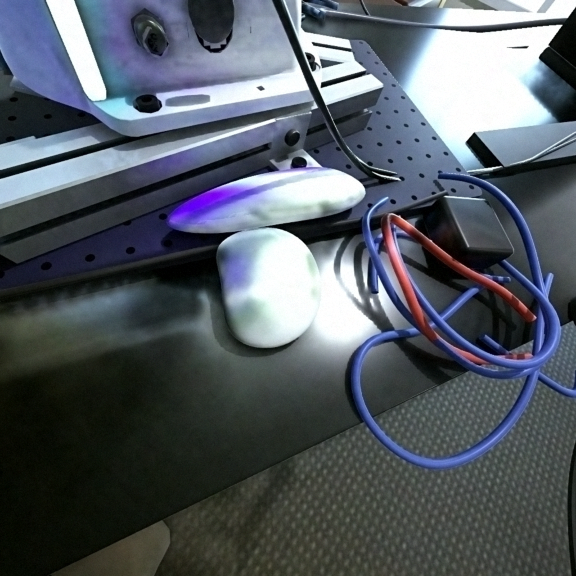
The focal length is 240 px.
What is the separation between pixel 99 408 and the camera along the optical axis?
145mm

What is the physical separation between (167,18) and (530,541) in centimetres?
145.6

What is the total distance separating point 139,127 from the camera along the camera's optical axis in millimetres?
148

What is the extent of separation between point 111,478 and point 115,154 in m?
0.19

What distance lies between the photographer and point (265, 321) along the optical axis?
157 mm

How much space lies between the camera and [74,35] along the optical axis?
0.393ft

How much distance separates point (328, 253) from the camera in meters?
0.21

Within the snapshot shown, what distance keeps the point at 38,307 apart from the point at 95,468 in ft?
0.36

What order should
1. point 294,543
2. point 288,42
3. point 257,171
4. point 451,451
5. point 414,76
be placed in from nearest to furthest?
point 288,42, point 257,171, point 414,76, point 294,543, point 451,451

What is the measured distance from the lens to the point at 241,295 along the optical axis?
157mm

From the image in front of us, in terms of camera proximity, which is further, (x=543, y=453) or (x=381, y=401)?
(x=543, y=453)

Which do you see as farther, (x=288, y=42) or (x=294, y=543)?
(x=294, y=543)

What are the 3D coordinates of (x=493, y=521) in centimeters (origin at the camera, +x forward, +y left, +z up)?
(79.8, -67.6, -76.9)

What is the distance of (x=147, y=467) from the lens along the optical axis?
13.8 cm

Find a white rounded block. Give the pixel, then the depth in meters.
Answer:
(267, 300), 0.159 meters

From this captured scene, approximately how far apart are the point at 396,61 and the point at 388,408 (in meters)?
0.49

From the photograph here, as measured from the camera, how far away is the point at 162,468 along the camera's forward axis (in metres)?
0.14

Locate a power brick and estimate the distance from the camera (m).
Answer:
(474, 246), 0.199 m

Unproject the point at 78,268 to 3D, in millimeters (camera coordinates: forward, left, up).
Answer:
(164, 142, 14)
